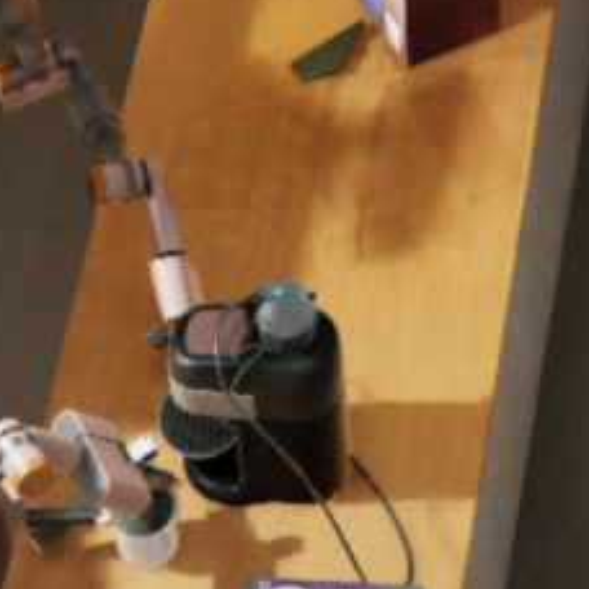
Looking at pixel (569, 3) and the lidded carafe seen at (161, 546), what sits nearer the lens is the lidded carafe seen at (161, 546).
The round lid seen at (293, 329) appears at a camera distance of 4.48 m.
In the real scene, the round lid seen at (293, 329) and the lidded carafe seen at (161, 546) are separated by 0.37 m, point to point.
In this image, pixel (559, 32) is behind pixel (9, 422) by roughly 1.27 m.
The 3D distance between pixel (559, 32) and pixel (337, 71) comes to 0.60 m.
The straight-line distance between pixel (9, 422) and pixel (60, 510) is 0.29 m.
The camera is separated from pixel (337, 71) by 5.16 m.
